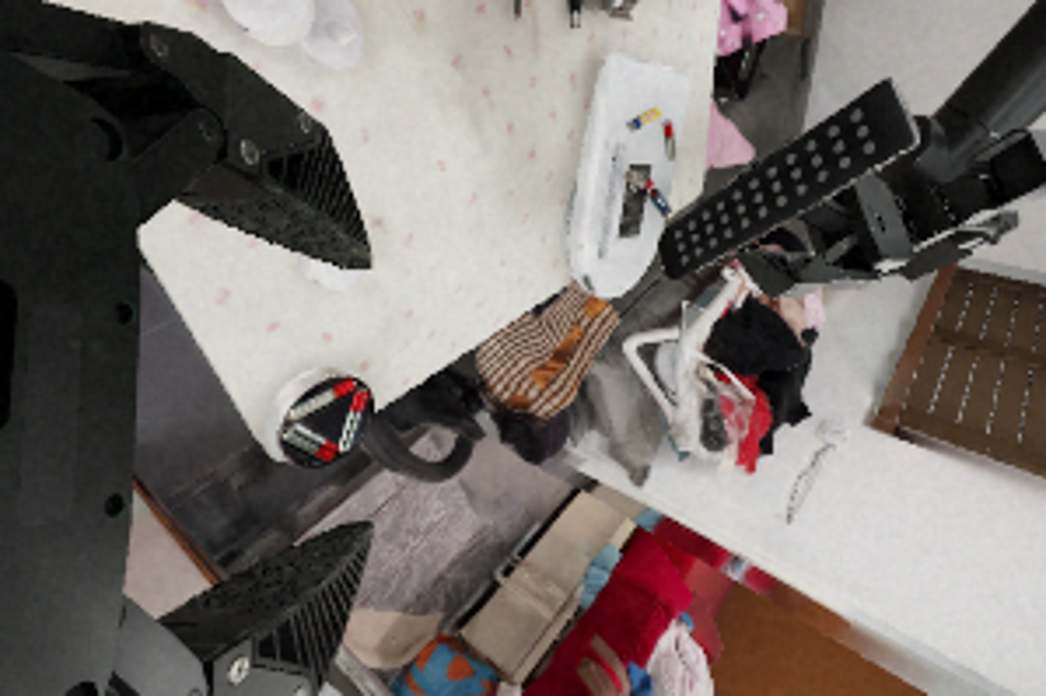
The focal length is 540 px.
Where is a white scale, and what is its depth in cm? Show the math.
Pixel: (599, 229)
Opposite edges: (594, 296), (653, 63)
Apparent span = √((653 - 594)² + (296 - 63)²) = 240 px
True span ≈ 22.3 cm
Depth = focal length · true span / apparent span = 540 · 22.3 / 240 = 50.2 cm
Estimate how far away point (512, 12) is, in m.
0.393
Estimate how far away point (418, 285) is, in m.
0.407
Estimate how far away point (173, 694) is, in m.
0.092
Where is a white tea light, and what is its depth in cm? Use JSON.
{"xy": [264, 1], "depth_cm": 24.4}
